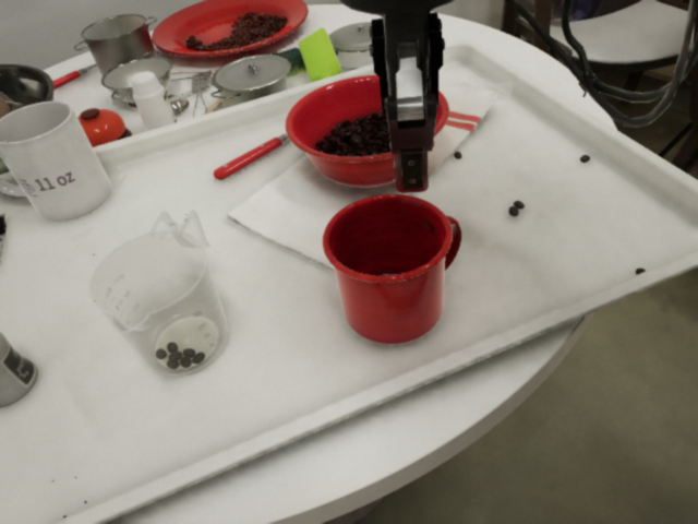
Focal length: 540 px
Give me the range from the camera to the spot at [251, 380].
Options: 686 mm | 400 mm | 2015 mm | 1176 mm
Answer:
400 mm
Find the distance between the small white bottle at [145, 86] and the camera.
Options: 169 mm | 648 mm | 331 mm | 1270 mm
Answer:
648 mm
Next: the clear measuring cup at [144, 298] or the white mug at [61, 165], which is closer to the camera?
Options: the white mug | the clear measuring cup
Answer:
the clear measuring cup
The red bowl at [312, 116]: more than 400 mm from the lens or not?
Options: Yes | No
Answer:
Yes
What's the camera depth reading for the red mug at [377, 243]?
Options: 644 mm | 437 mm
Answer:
437 mm
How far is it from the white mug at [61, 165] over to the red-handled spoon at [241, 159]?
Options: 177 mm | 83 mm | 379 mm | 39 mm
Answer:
177 mm
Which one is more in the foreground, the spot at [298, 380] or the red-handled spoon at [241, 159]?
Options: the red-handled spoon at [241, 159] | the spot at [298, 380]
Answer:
the spot at [298, 380]
